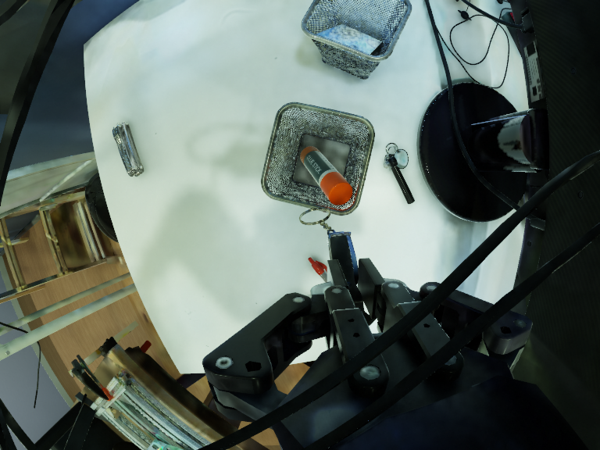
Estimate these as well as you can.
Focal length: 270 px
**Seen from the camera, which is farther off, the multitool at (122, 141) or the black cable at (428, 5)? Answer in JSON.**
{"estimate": "multitool"}

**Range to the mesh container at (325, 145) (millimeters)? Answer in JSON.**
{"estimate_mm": 354}

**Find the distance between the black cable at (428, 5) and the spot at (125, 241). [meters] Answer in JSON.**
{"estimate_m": 0.644}

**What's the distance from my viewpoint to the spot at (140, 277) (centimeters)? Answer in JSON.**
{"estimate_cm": 43.5}

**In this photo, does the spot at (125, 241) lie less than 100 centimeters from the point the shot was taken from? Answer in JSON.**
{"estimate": true}

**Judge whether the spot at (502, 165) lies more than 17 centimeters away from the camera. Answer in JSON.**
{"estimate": true}

